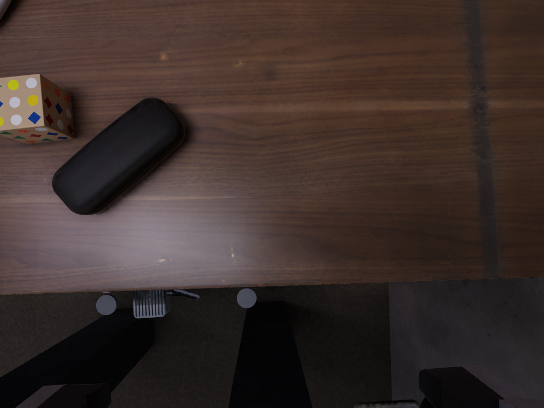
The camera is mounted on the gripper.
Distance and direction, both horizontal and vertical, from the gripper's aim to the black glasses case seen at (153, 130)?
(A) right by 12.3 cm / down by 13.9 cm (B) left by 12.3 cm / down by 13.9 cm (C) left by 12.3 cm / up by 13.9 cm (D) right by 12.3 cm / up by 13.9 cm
C
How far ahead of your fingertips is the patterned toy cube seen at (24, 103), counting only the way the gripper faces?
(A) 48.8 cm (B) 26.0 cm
B
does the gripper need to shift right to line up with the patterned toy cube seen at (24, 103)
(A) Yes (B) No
B
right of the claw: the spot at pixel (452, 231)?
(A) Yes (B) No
A
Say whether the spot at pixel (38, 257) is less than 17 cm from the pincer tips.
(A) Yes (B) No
B
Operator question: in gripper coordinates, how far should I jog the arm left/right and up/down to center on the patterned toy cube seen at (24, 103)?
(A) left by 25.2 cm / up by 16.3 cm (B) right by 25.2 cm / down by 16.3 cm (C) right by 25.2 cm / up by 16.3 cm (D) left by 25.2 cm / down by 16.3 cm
A
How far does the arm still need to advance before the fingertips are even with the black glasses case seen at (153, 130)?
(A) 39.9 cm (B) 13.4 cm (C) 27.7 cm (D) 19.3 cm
C
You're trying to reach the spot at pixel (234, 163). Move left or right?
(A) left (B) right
A
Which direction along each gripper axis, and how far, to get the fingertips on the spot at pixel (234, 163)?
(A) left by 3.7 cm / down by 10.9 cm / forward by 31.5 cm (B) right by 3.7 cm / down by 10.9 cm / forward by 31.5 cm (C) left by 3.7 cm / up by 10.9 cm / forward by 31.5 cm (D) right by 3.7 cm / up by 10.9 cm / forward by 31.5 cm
C
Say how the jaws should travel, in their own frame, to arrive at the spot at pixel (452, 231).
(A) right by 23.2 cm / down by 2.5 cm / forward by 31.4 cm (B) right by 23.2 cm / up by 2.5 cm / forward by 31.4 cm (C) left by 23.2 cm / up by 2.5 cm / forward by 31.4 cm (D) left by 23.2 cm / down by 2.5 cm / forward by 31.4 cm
B
